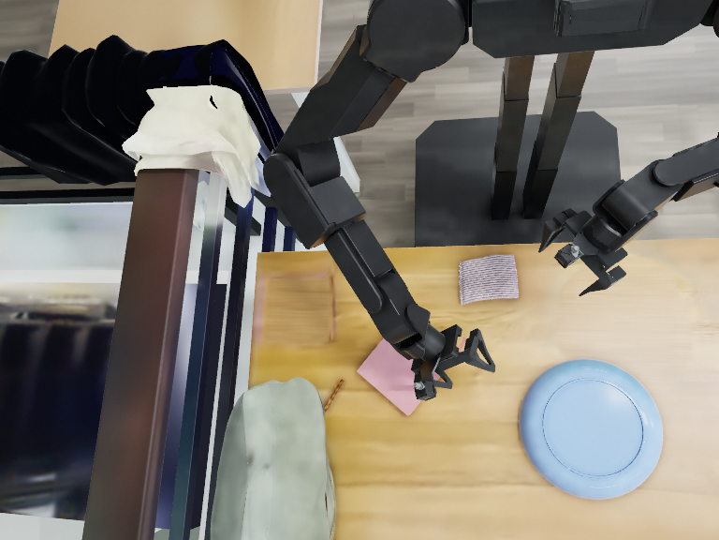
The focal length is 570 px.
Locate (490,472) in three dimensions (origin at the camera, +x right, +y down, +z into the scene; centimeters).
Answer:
(24.8, 38.3, 108.7)

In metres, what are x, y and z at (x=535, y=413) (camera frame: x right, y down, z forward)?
(0.327, 0.268, 1.066)

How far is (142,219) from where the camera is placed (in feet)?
3.572

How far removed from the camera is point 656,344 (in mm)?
1088

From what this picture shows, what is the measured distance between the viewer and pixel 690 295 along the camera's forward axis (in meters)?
1.098

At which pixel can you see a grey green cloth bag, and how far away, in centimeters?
(256, 493), 98.5 centimeters

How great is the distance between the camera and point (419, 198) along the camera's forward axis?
1.784m

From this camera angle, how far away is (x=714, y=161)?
847 mm

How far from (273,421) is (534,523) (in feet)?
1.684

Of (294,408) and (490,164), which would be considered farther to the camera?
(490,164)

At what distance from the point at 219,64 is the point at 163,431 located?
27.74 inches

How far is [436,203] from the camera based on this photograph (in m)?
1.769

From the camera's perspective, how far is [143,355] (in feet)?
3.342

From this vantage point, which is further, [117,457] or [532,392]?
[532,392]

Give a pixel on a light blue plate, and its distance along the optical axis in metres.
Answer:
(579, 409), 1.051 metres

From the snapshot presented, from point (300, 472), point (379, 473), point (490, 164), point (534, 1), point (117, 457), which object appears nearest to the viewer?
point (534, 1)

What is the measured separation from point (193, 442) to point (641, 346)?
2.991 ft

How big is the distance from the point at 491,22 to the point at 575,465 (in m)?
0.768

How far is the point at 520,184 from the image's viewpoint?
1.734 metres
